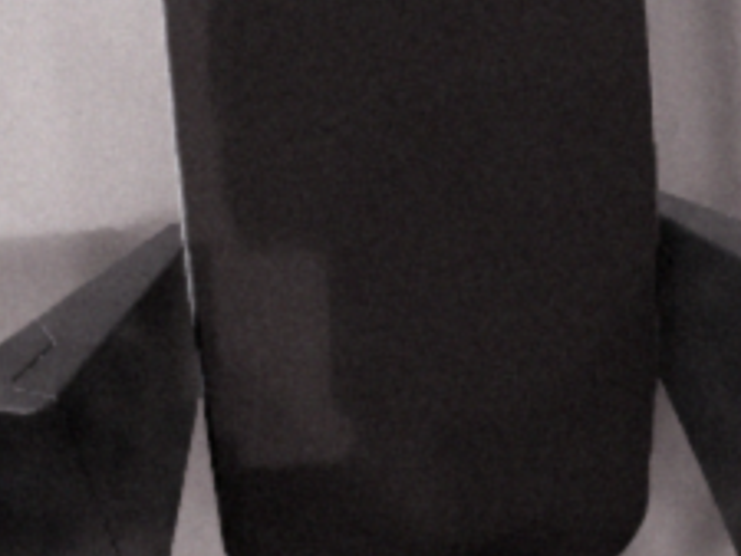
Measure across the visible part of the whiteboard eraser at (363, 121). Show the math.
Actual size ≈ 5.5 cm
Endpoints: (171, 137), (654, 97)
Size in the image = √((654 − 171)² + (137 − 97)²) = 485 px
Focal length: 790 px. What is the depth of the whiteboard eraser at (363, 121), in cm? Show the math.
Depth = focal length × actual size ÷ size in the image = 790 × 5.5 ÷ 485 = 9.0 cm
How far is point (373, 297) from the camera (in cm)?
8.9
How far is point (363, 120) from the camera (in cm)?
8.6
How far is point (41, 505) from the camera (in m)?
0.058
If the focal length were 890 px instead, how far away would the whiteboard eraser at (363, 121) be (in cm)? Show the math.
Depth = focal length × actual size ÷ size in the image = 890 × 5.5 ÷ 485 = 10.1 cm
